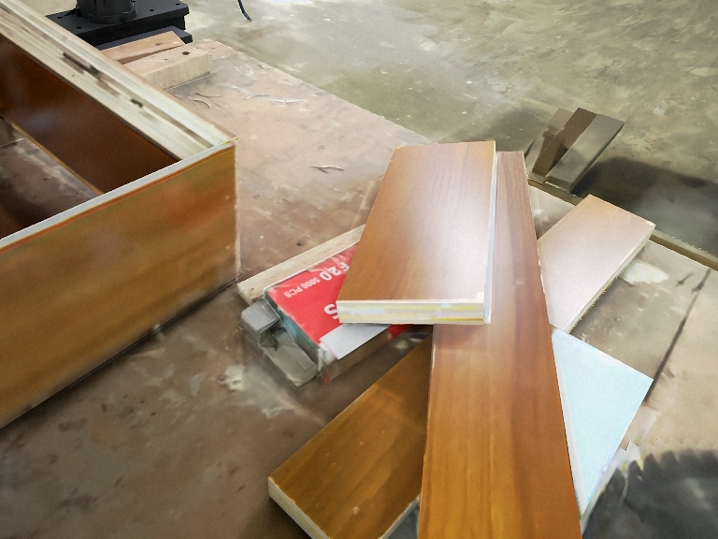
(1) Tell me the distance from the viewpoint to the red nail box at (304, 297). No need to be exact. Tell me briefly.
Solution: The camera sees the red nail box at (304, 297) at a depth of 37 centimeters.
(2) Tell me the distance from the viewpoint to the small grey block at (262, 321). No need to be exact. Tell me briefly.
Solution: The camera sees the small grey block at (262, 321) at a depth of 36 centimeters.
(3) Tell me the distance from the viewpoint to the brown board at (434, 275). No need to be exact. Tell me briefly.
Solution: The camera sees the brown board at (434, 275) at a depth of 35 centimeters.
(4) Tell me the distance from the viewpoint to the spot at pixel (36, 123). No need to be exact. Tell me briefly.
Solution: The camera sees the spot at pixel (36, 123) at a depth of 45 centimeters.
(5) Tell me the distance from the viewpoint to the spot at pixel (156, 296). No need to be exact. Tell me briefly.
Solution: The camera sees the spot at pixel (156, 296) at a depth of 34 centimeters.
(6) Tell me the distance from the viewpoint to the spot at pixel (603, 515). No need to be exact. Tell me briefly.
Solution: The camera sees the spot at pixel (603, 515) at a depth of 30 centimeters.
